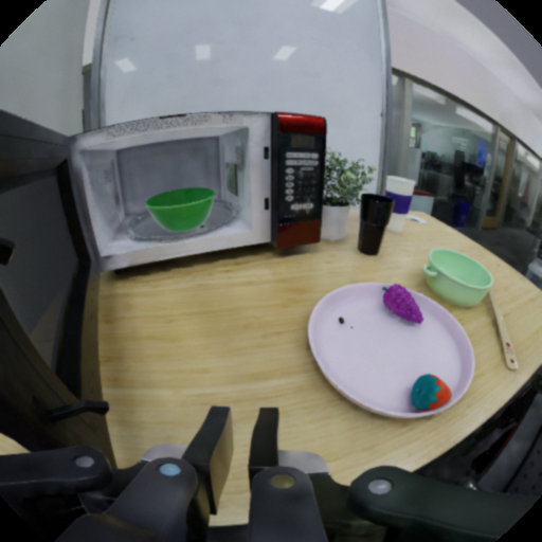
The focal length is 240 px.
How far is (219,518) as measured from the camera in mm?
124

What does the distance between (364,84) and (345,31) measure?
23.2 cm

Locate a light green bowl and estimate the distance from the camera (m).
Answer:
[458,286], 0.339 m

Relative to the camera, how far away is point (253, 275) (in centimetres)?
44.8

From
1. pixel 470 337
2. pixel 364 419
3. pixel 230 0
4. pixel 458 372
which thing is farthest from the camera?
pixel 230 0

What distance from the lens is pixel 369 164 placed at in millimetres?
824

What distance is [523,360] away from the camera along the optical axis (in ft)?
0.741

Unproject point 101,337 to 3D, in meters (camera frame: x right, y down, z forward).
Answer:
(-0.257, 0.100, 0.295)

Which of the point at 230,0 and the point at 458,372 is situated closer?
the point at 458,372

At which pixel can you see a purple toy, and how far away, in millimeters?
(397, 303), 328 millimeters

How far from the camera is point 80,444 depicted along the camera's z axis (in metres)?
0.094

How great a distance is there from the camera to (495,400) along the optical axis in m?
0.188

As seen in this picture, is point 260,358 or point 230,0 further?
point 230,0

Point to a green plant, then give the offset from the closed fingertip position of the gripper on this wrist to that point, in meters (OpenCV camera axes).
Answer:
[331,220], offset (0.154, -0.180, 0.478)

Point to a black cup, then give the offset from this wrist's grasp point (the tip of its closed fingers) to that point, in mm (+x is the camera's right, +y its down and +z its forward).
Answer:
(371, 208), offset (216, -191, 385)

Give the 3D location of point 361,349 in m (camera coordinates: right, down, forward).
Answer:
(0.118, 0.103, 0.291)

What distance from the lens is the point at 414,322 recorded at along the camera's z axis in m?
0.329

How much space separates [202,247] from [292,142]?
0.259 meters

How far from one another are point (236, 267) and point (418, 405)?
387mm

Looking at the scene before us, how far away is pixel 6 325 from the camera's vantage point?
0.071 meters

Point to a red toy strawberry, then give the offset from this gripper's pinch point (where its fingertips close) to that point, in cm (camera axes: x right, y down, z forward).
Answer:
(426, 393), offset (16.9, 6.6, 11.5)

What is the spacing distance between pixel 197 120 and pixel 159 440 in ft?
1.484
